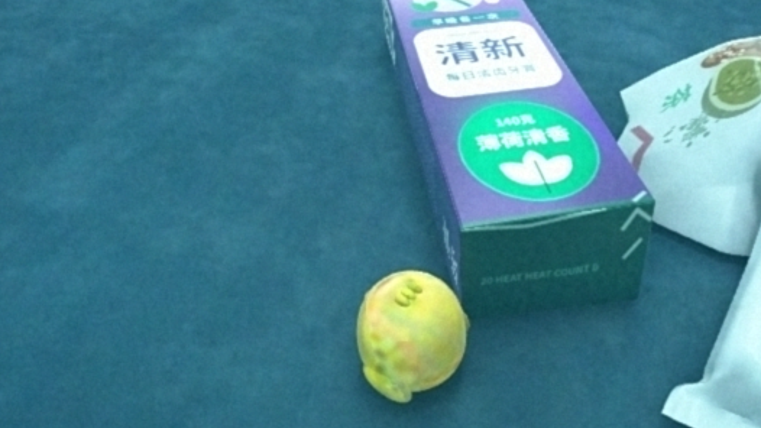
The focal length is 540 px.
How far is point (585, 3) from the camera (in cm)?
30.5
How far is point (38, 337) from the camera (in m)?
0.165
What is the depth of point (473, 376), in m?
0.155
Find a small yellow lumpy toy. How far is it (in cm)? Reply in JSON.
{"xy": [392, 349], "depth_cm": 13.4}
